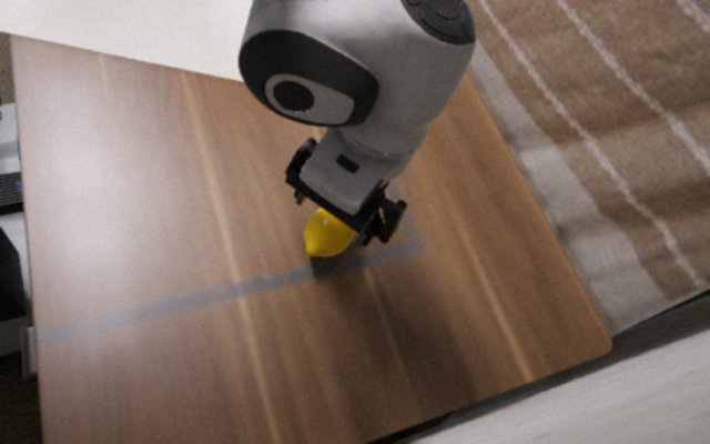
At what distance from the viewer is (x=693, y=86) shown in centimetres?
60.9

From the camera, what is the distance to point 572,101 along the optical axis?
768 millimetres

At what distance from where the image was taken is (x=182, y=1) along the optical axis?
2.764ft

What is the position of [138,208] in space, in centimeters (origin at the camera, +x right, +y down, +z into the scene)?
(-27.7, -1.8, 65.3)

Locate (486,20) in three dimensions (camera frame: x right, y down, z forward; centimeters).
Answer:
(23.3, -35.7, 90.6)

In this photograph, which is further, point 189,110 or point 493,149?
point 493,149

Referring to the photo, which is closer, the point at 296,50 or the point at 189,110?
the point at 296,50

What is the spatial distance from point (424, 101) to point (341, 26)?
0.283ft

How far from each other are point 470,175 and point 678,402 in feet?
2.472

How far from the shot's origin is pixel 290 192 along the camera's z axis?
0.724 meters

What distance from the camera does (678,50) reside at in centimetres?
61.3

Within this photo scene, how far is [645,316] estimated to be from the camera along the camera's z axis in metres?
0.715

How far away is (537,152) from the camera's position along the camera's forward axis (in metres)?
0.847

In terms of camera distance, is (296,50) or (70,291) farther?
(70,291)

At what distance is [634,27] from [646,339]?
1.674ft

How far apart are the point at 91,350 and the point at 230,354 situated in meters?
0.149

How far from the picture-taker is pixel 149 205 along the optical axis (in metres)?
0.658

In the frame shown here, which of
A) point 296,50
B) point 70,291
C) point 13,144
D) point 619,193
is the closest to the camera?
point 296,50

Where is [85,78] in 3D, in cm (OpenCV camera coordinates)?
(-38.2, -20.4, 72.5)

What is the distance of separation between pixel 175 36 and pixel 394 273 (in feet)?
1.657

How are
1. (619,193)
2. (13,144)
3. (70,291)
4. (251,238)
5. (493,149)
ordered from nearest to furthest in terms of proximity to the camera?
(70,291), (251,238), (619,193), (493,149), (13,144)

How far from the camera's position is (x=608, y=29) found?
694 millimetres

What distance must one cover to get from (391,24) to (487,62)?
2.039 ft
